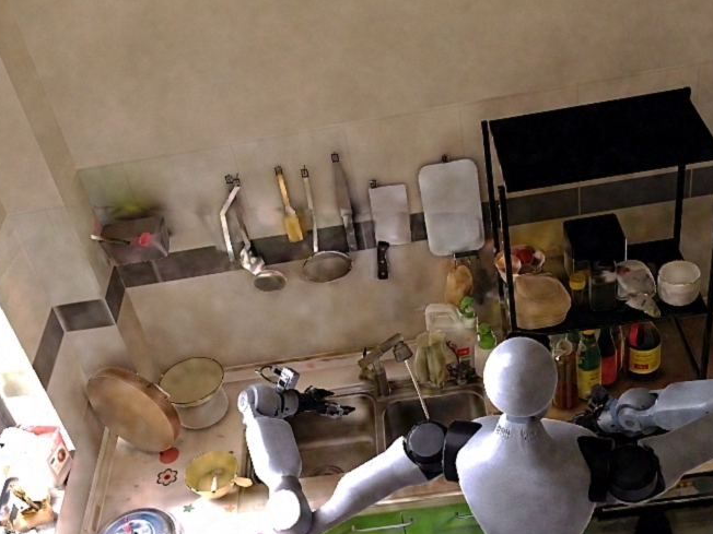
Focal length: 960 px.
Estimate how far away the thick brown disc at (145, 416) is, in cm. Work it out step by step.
Actual span ≈ 29.6 cm
Edges: (92, 376), (176, 439)
Apparent span = √((176 - 92)² + (439 - 376)²) = 105 px
Distance from the camera = focal length · actual span / apparent span = 960 · 29.6 / 105 = 270.6 cm
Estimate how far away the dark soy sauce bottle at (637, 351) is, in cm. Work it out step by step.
Actual span ≈ 9.5 cm
Edges: (624, 351), (660, 351)
Apparent span = 660 - 624 = 36 px
Distance from the camera = focal length · actual span / apparent span = 960 · 9.5 / 36 = 253.3 cm
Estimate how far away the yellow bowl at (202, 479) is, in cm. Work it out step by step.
Actual span ≈ 15.1 cm
Edges: (187, 484), (238, 465)
Apparent span = √((238 - 187)² + (484 - 465)²) = 54 px
Distance from the camera = focal length · actual span / apparent span = 960 · 15.1 / 54 = 268.4 cm
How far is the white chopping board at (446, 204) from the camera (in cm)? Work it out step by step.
Actual span ≈ 15.6 cm
Edges: (423, 208), (479, 199)
Apparent span = √((479 - 423)² + (208 - 199)²) = 57 px
Distance from the camera = focal length · actual span / apparent span = 960 · 15.6 / 57 = 262.7 cm
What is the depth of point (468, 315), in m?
2.767
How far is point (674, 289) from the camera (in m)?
2.444
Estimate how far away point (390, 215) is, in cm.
267.0
